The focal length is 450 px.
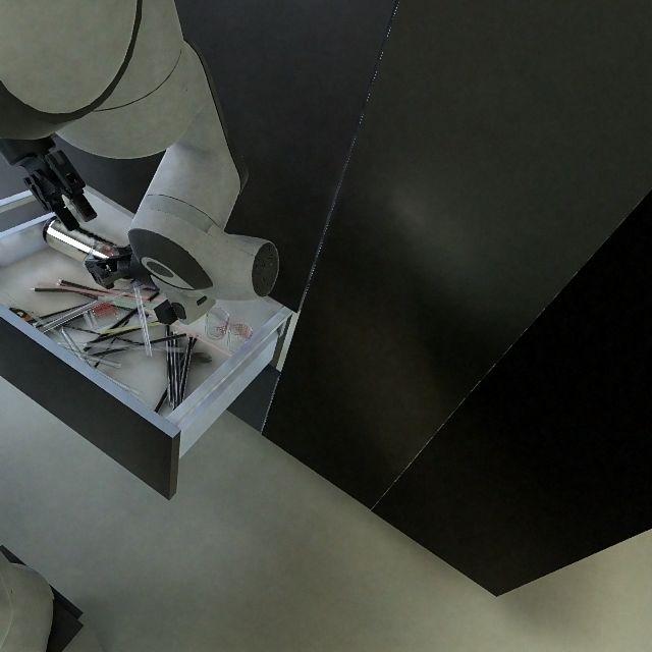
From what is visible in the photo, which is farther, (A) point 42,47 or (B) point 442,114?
(B) point 442,114

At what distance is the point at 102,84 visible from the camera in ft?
0.516

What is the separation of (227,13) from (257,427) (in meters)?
0.805

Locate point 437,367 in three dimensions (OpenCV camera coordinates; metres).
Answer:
(0.172, 0.064, 0.690)

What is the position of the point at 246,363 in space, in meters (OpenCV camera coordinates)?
(-0.143, 0.066, 0.796)

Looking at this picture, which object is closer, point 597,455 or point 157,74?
point 157,74

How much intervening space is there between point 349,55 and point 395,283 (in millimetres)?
290

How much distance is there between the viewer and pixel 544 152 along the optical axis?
463 millimetres

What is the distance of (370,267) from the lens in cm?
64.8

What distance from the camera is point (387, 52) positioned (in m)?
0.482

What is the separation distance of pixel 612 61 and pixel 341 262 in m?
0.382

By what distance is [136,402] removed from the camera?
1.908 feet

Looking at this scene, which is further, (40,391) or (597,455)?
(40,391)

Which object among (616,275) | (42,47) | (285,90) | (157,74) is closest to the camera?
(42,47)

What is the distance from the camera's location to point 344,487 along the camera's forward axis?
3.330ft

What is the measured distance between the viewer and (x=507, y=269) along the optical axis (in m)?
0.551

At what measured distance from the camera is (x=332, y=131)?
0.562 metres

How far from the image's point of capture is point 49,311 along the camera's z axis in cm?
82.5

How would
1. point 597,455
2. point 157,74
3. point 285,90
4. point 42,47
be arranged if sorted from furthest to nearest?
point 597,455 → point 285,90 → point 157,74 → point 42,47

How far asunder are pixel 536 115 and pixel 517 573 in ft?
2.750

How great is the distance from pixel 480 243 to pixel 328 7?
1.034ft

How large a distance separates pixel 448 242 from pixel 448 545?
2.259ft

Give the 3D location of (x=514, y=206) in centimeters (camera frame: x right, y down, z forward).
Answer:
(21.4, -13.6, 50.6)
